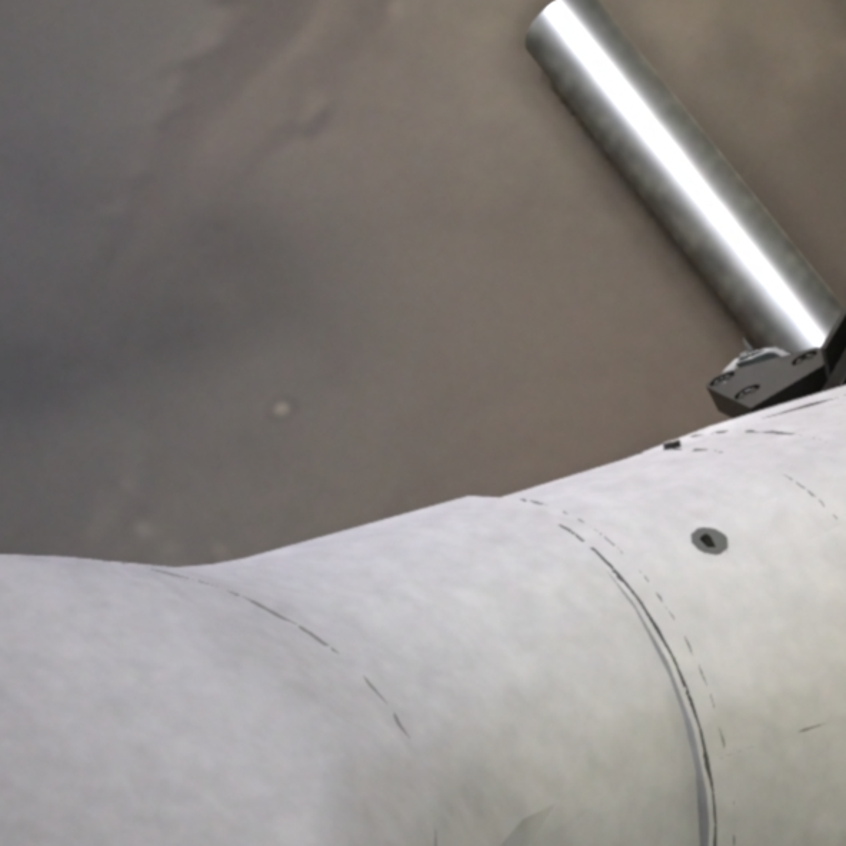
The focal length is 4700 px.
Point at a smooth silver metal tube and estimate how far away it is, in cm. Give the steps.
Position in the image: (763, 256)
Endpoints: (648, 204), (718, 148)
Size in the image = √((718 − 648)² + (204 − 148)²) = 90 px
Actual size ≈ 2.2 cm
Depth = focal length × actual size / size in the image = 4700 × 2.2 / 90 = 114.9 cm
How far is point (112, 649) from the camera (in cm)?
63.6
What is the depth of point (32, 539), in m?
1.13
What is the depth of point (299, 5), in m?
1.21
